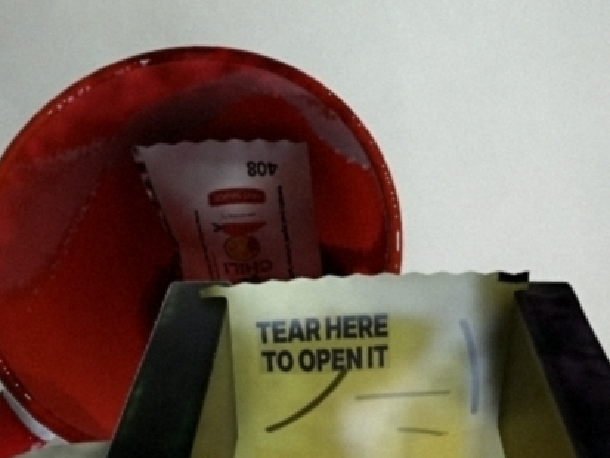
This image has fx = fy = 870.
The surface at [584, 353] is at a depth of 3.4 in.
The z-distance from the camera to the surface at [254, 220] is 8.9 in.
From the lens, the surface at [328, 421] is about 4.2 in away.
